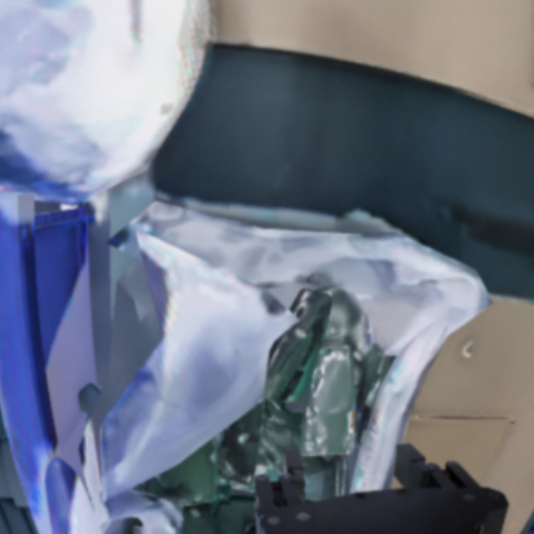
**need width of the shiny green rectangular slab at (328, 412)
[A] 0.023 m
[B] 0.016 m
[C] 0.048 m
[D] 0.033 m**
D

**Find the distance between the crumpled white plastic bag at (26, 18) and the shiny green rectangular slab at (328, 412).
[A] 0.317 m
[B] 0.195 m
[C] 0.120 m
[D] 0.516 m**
A

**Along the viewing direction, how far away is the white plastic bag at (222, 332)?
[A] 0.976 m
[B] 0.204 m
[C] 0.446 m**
B

